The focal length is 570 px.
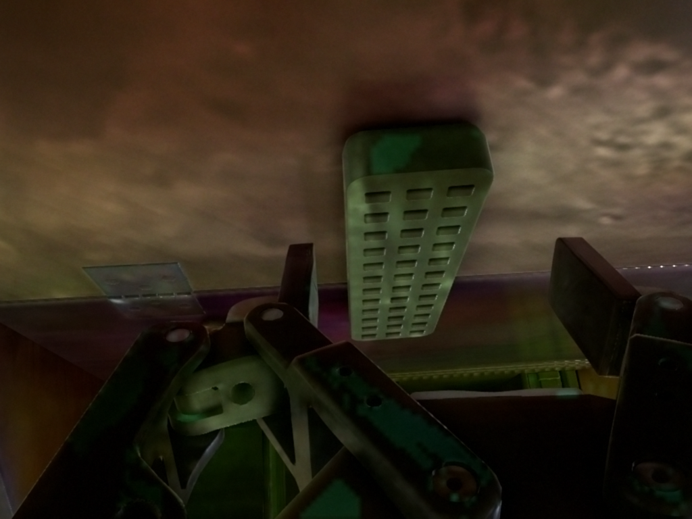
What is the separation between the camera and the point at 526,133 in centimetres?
18.6

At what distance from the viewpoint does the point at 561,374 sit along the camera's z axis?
52.2 centimetres

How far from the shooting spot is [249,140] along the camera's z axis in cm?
17.9

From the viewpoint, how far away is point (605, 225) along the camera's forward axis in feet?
0.825

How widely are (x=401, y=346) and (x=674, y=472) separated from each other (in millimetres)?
349

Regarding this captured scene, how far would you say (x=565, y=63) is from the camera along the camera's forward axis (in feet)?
0.520

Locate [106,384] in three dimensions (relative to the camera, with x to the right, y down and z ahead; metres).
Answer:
(-0.041, 0.022, 0.098)

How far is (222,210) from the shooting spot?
0.707 ft

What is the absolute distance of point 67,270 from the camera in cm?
25.2

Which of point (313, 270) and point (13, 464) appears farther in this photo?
point (13, 464)

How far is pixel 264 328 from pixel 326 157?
0.092m

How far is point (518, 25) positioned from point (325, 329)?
249 millimetres

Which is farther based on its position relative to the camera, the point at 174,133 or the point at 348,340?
the point at 348,340

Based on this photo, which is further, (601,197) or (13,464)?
(13,464)

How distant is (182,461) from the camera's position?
111mm

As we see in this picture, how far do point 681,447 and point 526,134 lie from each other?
13.1 centimetres

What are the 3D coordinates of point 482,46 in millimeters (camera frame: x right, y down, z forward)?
(36, -57, 150)
